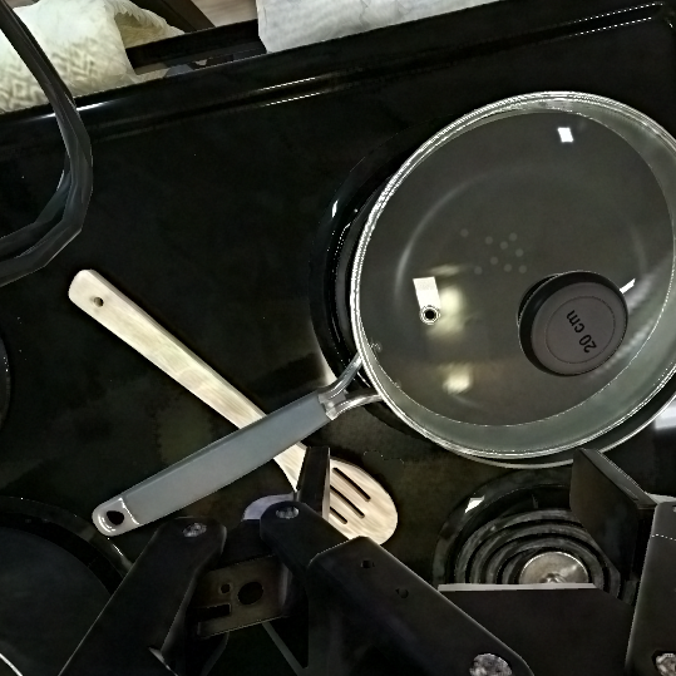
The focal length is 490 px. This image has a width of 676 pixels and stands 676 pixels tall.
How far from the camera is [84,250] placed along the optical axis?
1.224ft

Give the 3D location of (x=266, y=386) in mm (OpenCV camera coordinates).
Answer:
(-51, 37, 375)

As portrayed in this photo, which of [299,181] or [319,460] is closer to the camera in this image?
[319,460]

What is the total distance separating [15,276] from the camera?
0.373ft

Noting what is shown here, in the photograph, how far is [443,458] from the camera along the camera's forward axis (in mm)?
366

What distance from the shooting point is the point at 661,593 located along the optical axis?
0.07 meters

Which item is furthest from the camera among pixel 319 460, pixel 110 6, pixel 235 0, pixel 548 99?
pixel 235 0

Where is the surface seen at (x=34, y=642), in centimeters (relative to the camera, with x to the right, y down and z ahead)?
(-19.5, 19.9, 34.4)

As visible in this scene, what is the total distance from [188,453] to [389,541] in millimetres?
172

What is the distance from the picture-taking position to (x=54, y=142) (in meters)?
0.35

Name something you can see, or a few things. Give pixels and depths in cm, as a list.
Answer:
- long black bar (168, 53): 41.0 cm
- wooden spatula (198, 381): 37.2 cm
- pan (179, 479): 28.6 cm

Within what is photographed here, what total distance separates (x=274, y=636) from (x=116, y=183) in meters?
0.33

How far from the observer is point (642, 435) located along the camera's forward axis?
13.37 inches

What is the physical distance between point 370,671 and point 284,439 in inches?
8.66

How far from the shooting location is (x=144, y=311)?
371 mm

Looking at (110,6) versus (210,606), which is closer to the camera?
(210,606)

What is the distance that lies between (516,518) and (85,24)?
490mm

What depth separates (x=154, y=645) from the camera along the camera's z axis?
0.247ft
